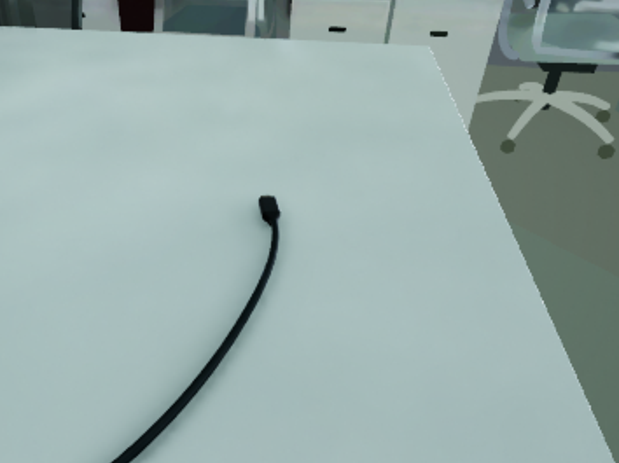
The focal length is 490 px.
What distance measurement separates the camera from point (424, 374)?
279 mm

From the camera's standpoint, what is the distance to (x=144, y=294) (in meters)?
0.299

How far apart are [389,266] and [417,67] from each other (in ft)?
1.423

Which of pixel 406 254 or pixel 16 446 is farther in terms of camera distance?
pixel 406 254

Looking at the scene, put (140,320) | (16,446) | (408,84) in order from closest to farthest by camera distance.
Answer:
(16,446) < (140,320) < (408,84)

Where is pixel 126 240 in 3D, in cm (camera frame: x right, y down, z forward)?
(-13.2, 0.6, 33.9)

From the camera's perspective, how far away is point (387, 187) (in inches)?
16.81

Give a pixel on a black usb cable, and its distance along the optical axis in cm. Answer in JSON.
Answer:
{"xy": [193, 388], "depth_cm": 24.6}

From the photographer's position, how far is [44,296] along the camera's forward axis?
0.288 meters

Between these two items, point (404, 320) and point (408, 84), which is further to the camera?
point (408, 84)

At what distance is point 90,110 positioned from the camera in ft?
1.666

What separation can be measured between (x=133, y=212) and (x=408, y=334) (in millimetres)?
215

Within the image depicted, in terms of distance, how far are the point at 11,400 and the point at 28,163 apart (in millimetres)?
254

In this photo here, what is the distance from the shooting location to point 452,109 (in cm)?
57.4

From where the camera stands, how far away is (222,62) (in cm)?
66.6

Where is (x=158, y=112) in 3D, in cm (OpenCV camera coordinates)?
(-16.9, -13.3, 51.6)

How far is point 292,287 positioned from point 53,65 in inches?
20.83

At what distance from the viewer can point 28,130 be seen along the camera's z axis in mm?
461
